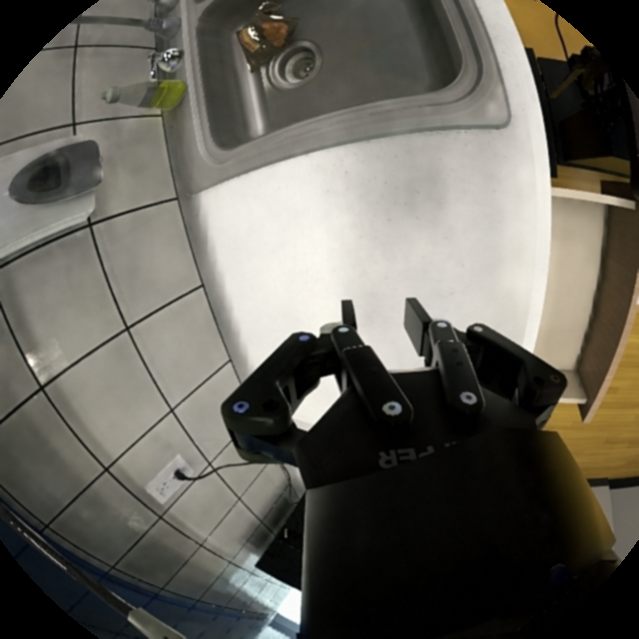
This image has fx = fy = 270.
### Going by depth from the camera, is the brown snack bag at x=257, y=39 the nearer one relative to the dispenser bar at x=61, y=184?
No.

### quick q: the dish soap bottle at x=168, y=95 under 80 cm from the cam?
Yes.

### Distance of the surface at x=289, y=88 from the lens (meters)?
0.380 m.

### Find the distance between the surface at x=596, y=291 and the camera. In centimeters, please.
30.8 cm.

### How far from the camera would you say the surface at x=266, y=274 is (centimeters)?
45.4 cm.

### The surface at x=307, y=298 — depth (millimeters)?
436 mm.

